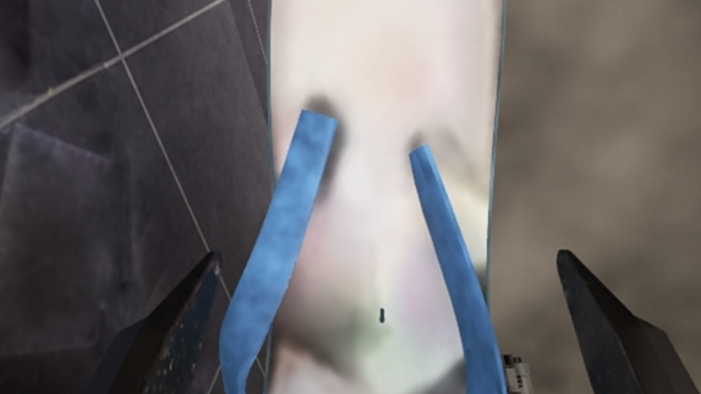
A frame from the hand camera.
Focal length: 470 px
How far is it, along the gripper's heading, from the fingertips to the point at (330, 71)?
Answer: 2.9 centimeters
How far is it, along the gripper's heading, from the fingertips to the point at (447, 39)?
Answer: 3.3 centimeters
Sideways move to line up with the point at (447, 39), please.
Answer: 1.8 centimeters to the right
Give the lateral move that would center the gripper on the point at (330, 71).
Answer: 1.8 centimeters to the left
